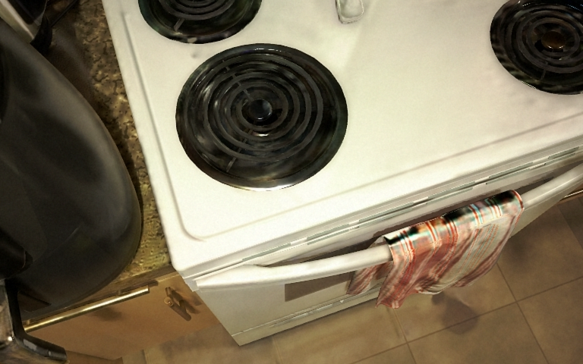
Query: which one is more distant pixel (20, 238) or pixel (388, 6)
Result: pixel (388, 6)
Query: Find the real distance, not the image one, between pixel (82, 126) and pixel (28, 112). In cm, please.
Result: 10.4
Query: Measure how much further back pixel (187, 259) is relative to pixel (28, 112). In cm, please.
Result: 19.4
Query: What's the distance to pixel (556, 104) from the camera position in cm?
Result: 71.0
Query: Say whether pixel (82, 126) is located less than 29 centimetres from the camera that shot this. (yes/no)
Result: no
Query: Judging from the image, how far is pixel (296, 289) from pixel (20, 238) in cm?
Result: 59.1
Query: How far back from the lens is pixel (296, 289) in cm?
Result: 96.4
